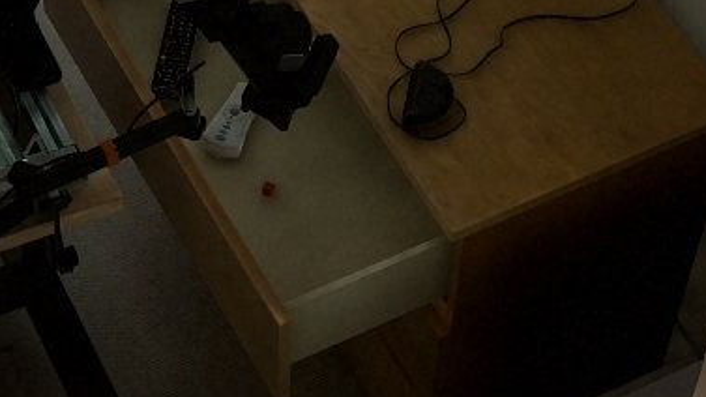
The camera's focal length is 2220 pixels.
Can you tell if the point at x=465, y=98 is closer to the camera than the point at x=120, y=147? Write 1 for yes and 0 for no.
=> 0
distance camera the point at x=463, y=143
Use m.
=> about 3.12 meters
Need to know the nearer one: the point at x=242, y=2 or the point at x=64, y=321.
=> the point at x=242, y=2
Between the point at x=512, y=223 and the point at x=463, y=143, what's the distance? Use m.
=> about 0.13 meters
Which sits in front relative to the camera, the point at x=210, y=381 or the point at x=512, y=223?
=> the point at x=512, y=223
